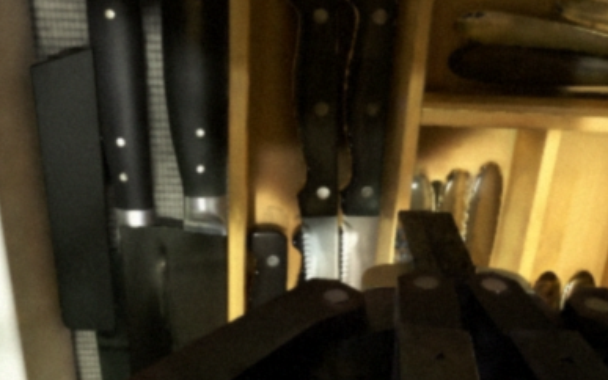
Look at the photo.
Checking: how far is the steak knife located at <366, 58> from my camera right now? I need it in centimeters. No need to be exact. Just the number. 28
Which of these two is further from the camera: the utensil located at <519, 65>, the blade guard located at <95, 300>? blade guard
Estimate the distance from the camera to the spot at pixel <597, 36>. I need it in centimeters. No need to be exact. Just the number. 27
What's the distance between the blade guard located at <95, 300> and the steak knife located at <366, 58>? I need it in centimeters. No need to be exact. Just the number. 18
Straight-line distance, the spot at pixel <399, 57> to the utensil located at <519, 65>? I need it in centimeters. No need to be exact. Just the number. 5
